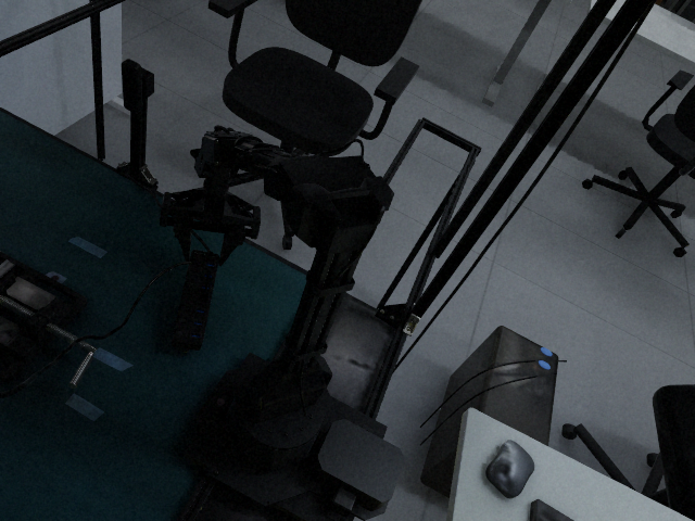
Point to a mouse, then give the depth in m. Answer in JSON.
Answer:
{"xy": [502, 469], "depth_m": 0.870}

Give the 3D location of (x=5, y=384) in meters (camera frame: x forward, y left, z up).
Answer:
(0.727, 0.468, -0.170)

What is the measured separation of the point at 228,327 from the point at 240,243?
14.9 cm

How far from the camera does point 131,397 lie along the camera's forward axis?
30.22 inches

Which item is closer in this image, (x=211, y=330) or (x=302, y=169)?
(x=302, y=169)

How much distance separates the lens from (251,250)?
39.68 inches

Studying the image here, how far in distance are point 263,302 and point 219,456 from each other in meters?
0.291

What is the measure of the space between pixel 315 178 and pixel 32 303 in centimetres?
54.0

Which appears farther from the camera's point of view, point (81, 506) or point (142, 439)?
point (142, 439)

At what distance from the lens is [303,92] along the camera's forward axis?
1855 mm

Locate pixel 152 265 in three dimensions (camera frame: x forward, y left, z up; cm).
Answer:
(91.9, 33.8, -0.8)

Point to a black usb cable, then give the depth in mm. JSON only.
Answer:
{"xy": [25, 383], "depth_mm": 349}

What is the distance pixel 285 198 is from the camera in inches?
19.47

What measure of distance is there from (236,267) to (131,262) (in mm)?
177

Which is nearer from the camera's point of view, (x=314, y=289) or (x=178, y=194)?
(x=314, y=289)

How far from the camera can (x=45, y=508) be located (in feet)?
2.139

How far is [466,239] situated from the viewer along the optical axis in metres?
0.825

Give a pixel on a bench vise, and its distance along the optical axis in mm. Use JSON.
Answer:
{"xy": [19, 345], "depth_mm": 738}

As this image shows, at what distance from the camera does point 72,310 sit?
2.622 feet

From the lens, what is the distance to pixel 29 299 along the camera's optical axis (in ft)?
2.564
